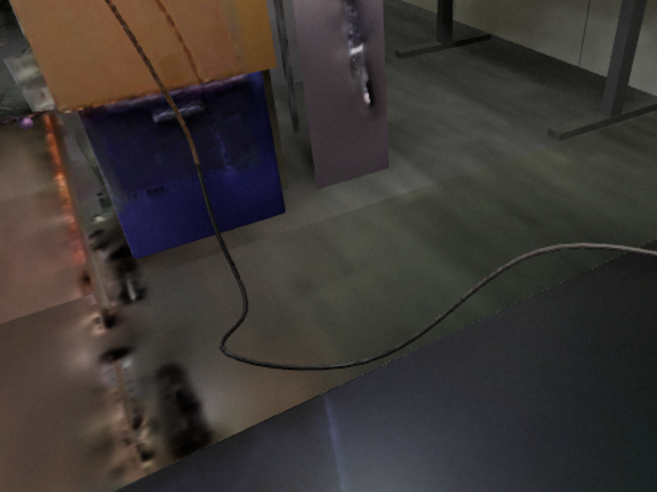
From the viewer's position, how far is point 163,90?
0.505 m

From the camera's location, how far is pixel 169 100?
0.511 meters

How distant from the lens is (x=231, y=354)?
1.546 ft

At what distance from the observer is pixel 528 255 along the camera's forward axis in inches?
16.66

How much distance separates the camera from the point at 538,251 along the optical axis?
16.51 inches

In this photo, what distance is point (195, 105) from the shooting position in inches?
65.25

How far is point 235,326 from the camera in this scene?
50.2cm

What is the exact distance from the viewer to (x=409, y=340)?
18.85 inches
